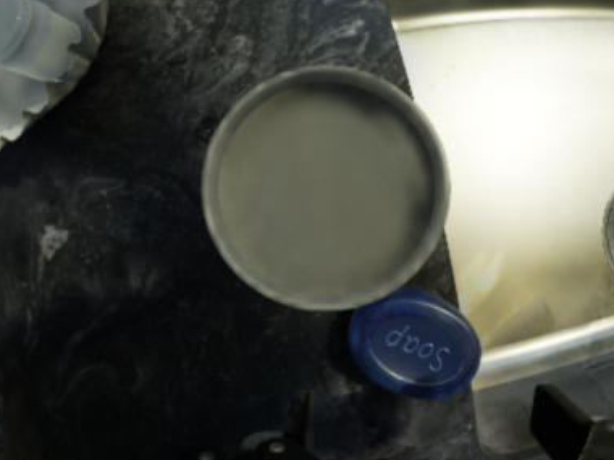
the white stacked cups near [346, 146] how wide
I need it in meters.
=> About 0.058 meters, judging by the image.
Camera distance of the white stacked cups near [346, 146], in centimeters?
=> 9.8 centimeters or so.
